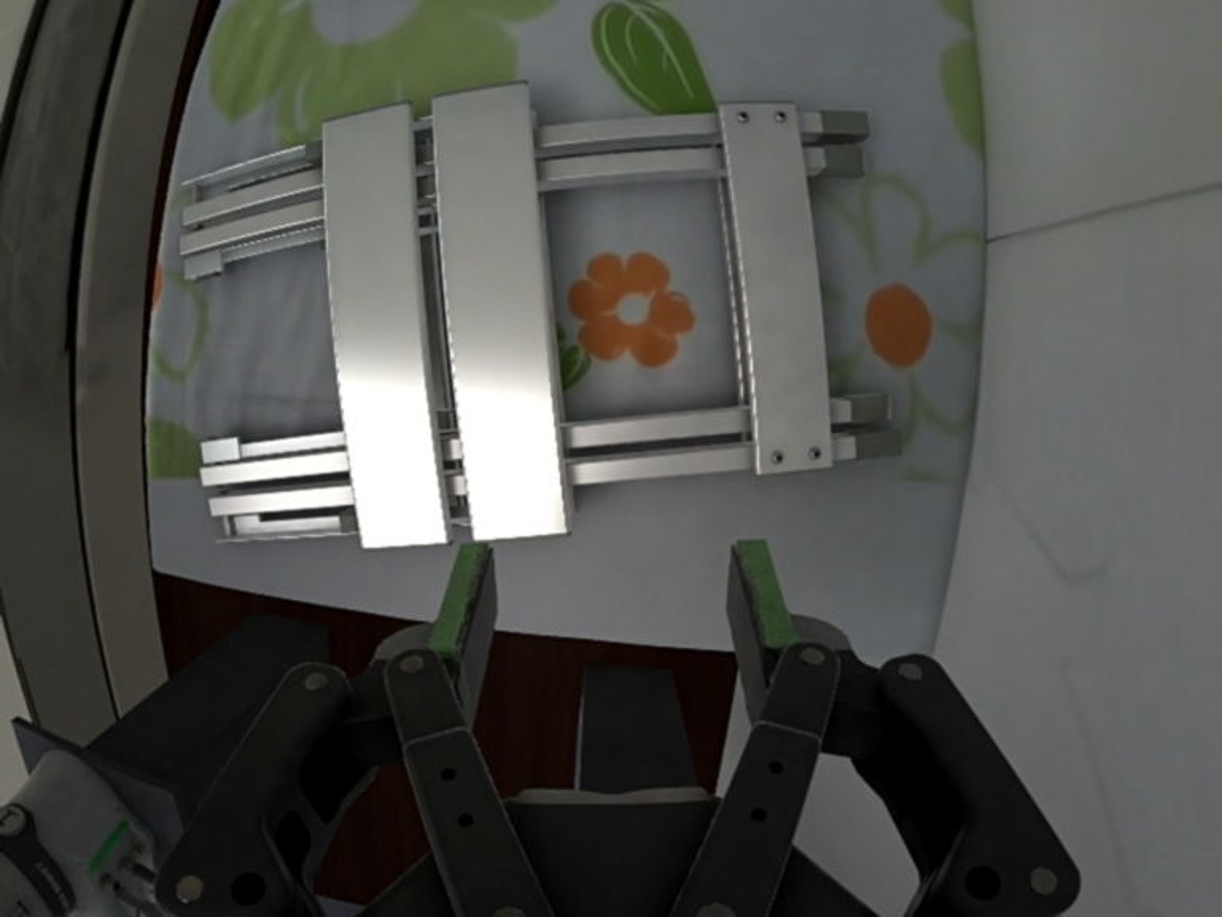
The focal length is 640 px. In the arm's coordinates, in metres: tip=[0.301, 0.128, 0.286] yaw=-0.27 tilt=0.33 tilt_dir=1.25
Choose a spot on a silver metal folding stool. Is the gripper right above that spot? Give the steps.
Silver metal folding stool: pixel (509, 371)
Going straight down, the gripper lands at: (605, 449)
Gap right in the image: about -0.050 m
Gap up in the image: about 0.048 m
Image right, in the arm's axes = (cos(yaw), sin(yaw)) = (cos(-0.27), sin(-0.27)) = (0.964, -0.267)
Image up, in the arm's axes = (-sin(yaw), cos(yaw)) = (0.267, 0.964)
Move = gap right * image right + gap up * image up = -0.050 * (0.964, -0.267) + 0.048 * (0.267, 0.964) = (-0.035, 0.060) m
New position = tip + move = (0.301, 0.128) + (-0.035, 0.060) = (0.266, 0.188) m
Distance to move = sqrt((-0.035)^2 + 0.060^2) = 0.069 m
Lined up (within 0.02 m)? 0.069 >= 0.02, so no
